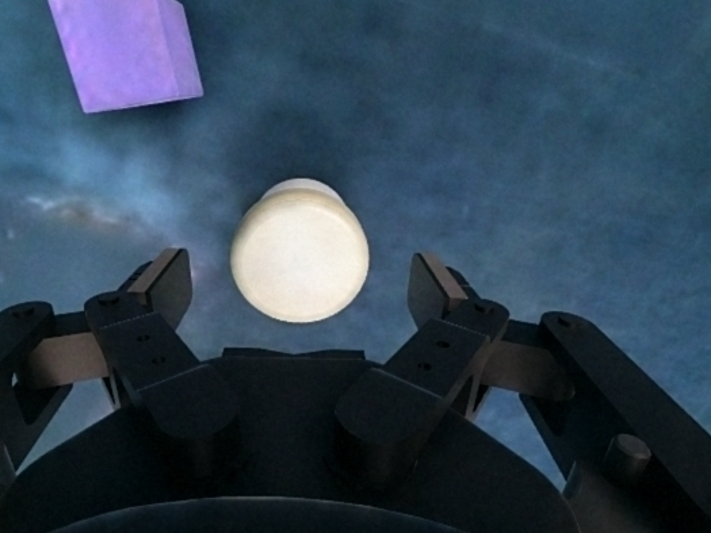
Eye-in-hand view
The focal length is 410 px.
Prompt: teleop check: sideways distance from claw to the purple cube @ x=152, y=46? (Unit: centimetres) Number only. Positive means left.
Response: 5.2

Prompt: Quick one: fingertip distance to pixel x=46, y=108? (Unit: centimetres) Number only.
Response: 13.8

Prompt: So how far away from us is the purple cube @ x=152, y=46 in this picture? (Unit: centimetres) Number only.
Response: 14.3

